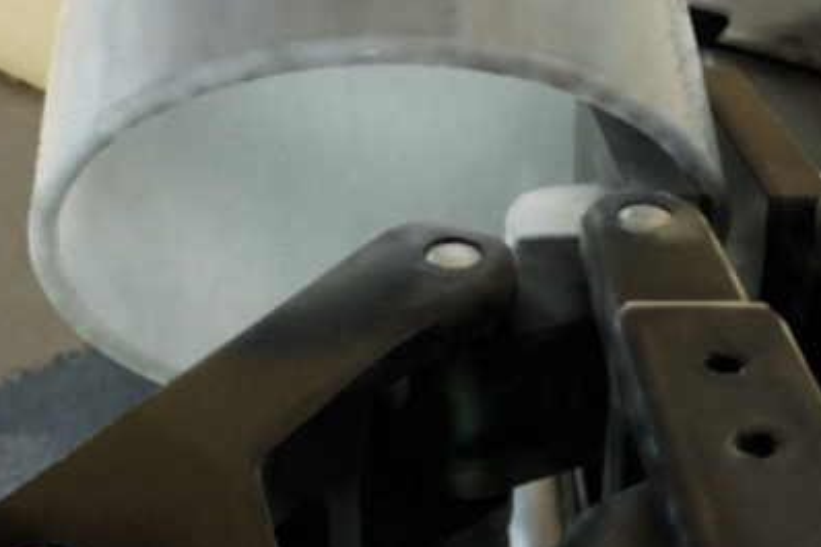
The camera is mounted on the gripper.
you're the gripper. is the drip tray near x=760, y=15 less than 26 centimetres from your fingertips? Return a boolean.
=> True
